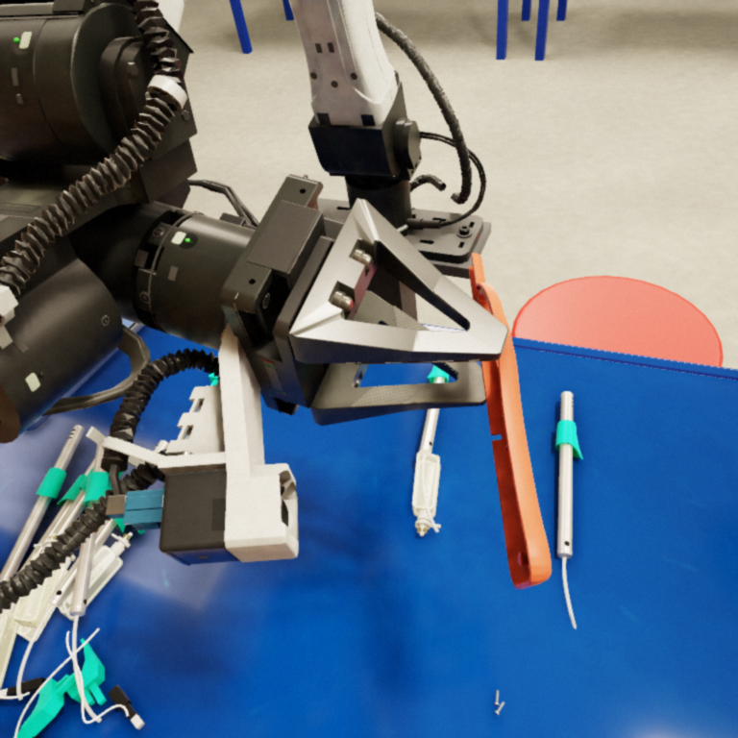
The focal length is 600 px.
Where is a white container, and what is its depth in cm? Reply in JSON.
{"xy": [104, 569], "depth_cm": 39.3}
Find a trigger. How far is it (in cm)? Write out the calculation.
Pixel: (94, 673)
Opposite edges: (91, 648), (94, 703)
Size in pixels = √((94 - 91)² + (703 - 648)²) = 55 px
Physical size ≈ 3.1 cm
Depth = focal length × physical size / size in pixels = 600 × 3.1 / 55 = 33.8 cm
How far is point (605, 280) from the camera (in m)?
0.990
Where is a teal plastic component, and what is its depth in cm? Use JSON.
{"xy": [40, 716], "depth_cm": 33.2}
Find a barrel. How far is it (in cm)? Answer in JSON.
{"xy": [566, 441], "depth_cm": 41.5}
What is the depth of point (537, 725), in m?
0.314
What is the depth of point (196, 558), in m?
0.222
